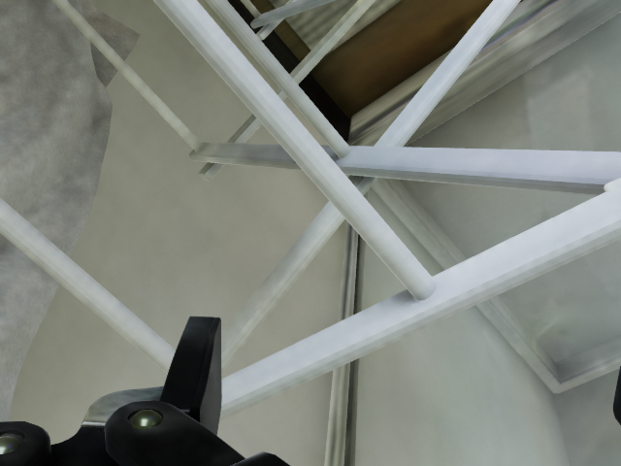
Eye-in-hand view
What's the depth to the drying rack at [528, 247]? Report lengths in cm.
Roughly 25.4 centimeters.
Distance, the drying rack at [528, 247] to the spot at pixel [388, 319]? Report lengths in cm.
~5.8 centimeters
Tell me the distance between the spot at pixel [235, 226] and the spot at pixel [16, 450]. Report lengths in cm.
Around 79.7 centimeters.
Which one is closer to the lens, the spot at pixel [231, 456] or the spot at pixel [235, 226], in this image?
The spot at pixel [231, 456] is in front.
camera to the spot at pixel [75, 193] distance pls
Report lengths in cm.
Its depth is about 56.6 centimeters.
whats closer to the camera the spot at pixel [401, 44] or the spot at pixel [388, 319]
The spot at pixel [388, 319] is in front.
